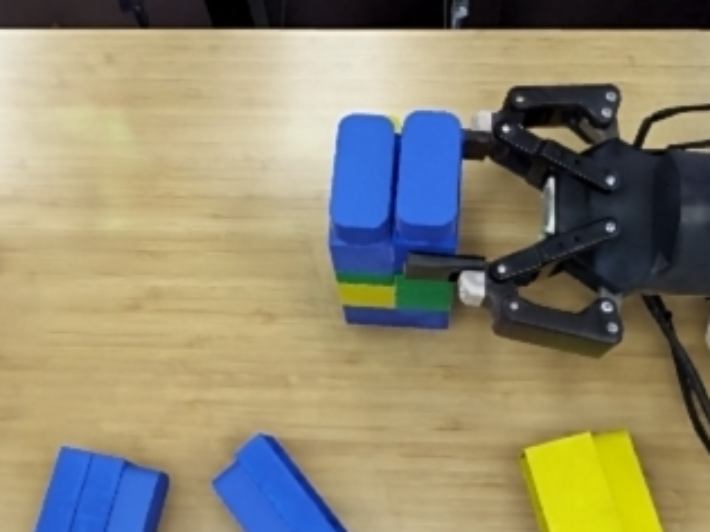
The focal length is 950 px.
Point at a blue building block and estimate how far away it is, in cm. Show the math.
Position in the image: (370, 147)
Edges: (359, 272), (368, 113)
Apparent size = √((368 − 359)² + (272 − 113)²) = 159 px
Physical size ≈ 8.1 cm
Distance = focal length × physical size / apparent size = 950 × 8.1 / 159 = 48.4 cm
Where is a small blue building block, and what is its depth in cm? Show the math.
Position in the image: (420, 222)
Edges: (424, 252), (432, 110)
Apparent size = √((432 − 424)² + (252 − 110)²) = 142 px
Physical size ≈ 6.7 cm
Distance = focal length × physical size / apparent size = 950 × 6.7 / 142 = 44.8 cm
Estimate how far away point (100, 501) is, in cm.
52.2
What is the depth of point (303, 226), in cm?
60.6
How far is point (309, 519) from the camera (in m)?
0.51
